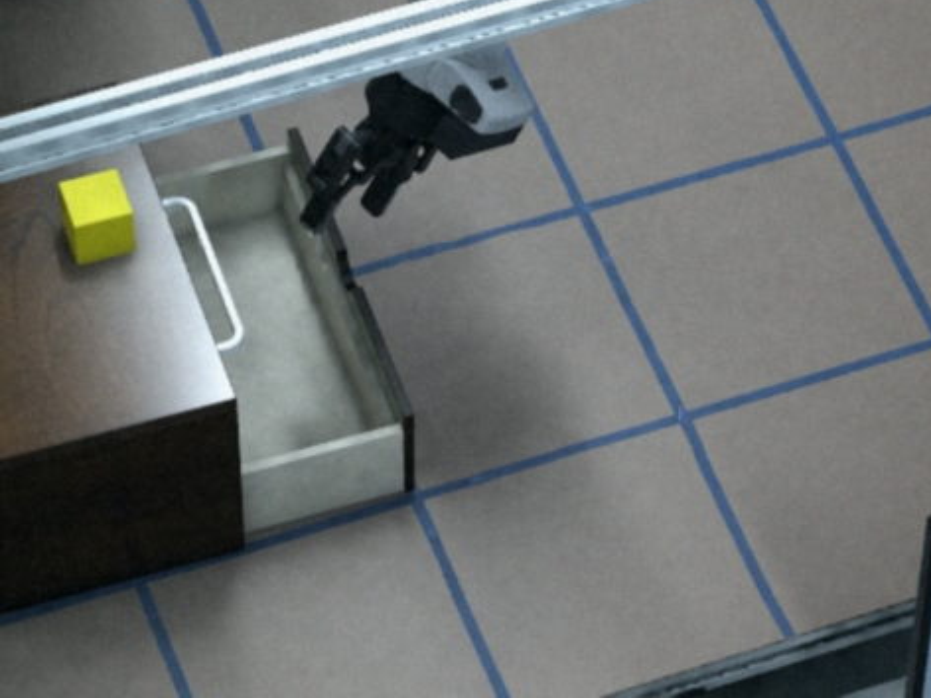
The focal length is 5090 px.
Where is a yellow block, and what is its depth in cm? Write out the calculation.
Location: (93, 217)
Edges: (86, 175), (107, 257)
Size in pixels = sqrt((107 - 86)**2 + (257 - 175)**2) = 85 px
Actual size ~ 6.9 cm
Distance from the camera = focal length * actual size / size in pixels = 5090 * 6.9 / 85 = 413.2 cm
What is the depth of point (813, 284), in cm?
439.3
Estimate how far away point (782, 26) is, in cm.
457.0
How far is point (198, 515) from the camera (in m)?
4.146
